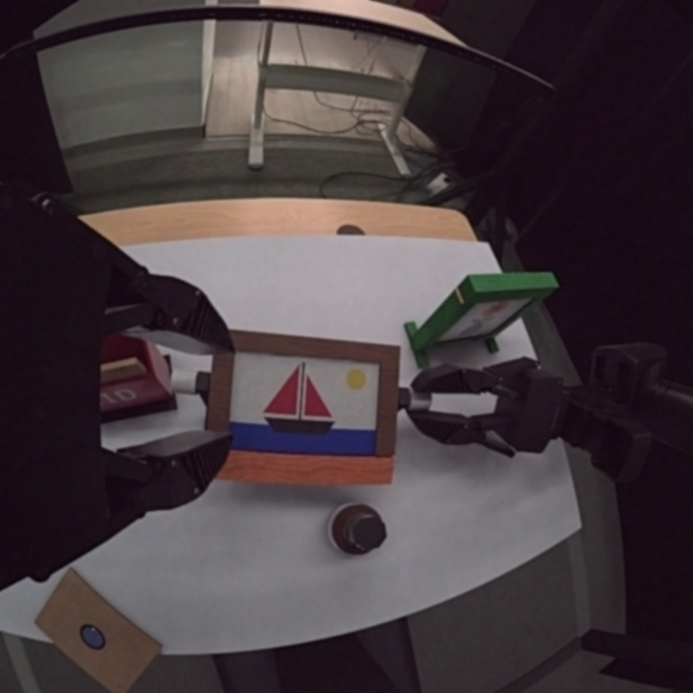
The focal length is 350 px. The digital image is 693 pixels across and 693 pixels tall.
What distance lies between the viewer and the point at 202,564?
0.904ft

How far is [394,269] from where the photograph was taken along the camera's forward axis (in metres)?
0.483

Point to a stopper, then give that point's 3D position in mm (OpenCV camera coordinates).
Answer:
[374, 530], at (25, 159, 270)

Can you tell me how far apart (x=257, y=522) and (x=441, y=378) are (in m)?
0.227

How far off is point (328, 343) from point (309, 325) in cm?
13.2

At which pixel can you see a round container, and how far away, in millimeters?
(337,536), 291 millimeters

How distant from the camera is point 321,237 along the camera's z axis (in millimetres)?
475

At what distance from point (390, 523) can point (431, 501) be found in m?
0.056

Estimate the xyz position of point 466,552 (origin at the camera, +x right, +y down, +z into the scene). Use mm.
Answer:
(142, 243, 341)

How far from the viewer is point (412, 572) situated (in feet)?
1.049

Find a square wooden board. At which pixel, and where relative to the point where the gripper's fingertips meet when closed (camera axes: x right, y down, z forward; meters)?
[89,620], offset (-0.193, 0.257, 0.024)

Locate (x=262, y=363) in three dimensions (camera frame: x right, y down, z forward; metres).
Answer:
(-0.068, 0.014, 0.275)

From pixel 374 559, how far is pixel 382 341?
256 mm

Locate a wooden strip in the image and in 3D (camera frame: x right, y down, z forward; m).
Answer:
[257, 464], at (-0.071, 0.094, 0.260)

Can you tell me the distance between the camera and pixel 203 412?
1.116 feet

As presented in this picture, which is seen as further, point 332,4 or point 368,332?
point 332,4

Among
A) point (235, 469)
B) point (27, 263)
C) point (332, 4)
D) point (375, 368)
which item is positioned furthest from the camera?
point (332, 4)

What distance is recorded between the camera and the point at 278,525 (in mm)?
312

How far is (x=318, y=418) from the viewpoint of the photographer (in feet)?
0.917

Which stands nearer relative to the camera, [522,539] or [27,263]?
[27,263]

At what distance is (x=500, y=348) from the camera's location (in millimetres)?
474
